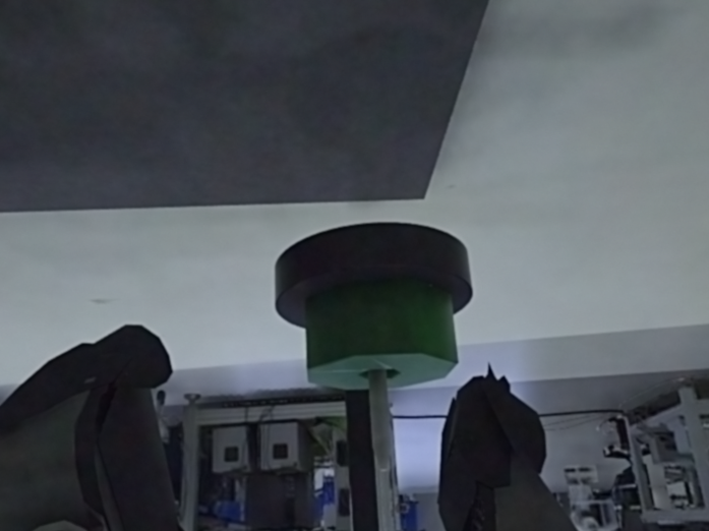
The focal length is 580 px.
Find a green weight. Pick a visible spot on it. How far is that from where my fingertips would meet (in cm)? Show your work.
Where the fingertips would meet: at (309, 397), depth: about 12.9 cm
Green weight: at (402, 321), depth: about 14.4 cm
Forward = object depth - fingertip depth = 14.4 - 12.9 = 1.5 cm
Right of the fingertips: about 2.3 cm
Down from the fingertips: about -1.7 cm
Straight-line distance = sqrt(forward^2 + right^2 + down^2) = sqrt(1.5^2 + 2.3^2 + (-1.7)^2) = 3.2 cm
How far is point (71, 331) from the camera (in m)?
0.433
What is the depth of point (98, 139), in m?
0.201
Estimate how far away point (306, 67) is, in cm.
17.1
